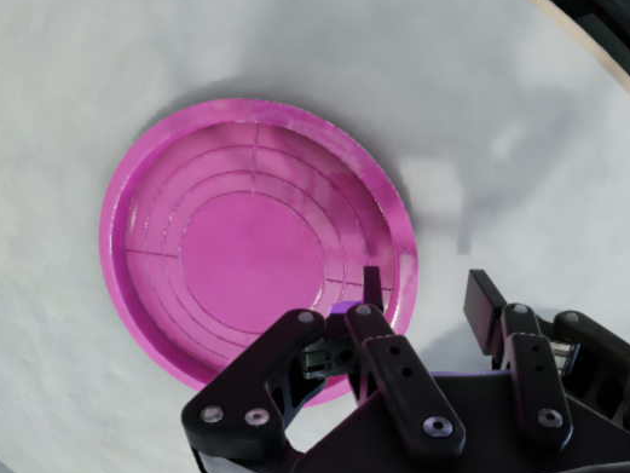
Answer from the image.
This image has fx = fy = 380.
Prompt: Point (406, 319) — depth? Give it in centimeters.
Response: 18.2

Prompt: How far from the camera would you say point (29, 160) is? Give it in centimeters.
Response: 20.2

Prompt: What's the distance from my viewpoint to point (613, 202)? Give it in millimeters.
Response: 164

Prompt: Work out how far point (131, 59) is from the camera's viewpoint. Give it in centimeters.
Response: 17.5

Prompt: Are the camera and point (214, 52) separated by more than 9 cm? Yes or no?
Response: yes

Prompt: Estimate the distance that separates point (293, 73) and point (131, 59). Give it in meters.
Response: 0.092

